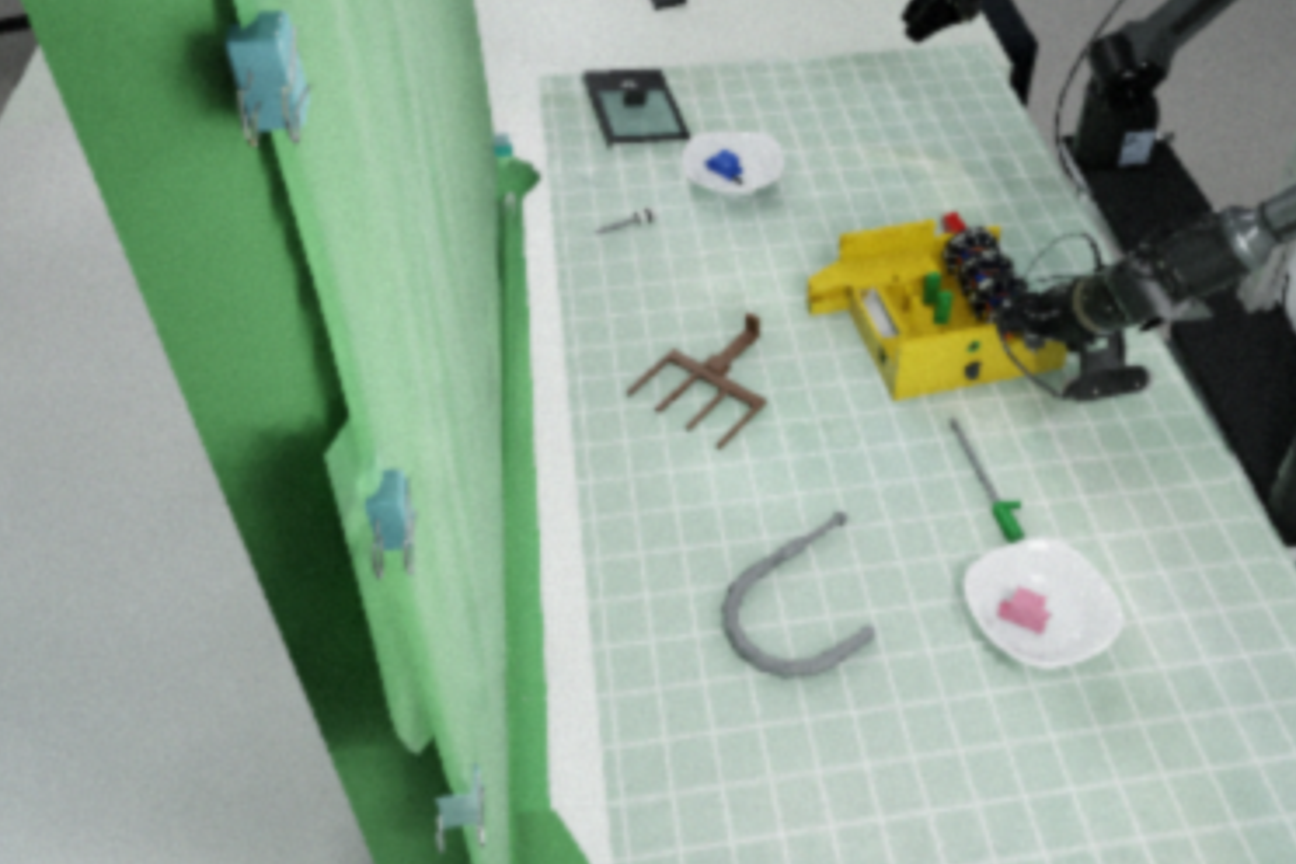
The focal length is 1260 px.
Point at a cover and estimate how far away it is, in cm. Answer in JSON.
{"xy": [639, 102], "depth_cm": 170.8}
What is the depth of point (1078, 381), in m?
1.169
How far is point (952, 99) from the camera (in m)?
1.754
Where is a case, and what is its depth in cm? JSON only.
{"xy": [865, 283], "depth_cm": 139.3}
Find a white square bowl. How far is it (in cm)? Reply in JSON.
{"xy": [1074, 597], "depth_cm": 112.8}
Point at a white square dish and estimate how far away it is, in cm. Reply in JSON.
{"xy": [764, 148], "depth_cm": 161.6}
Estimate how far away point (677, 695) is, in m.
1.061
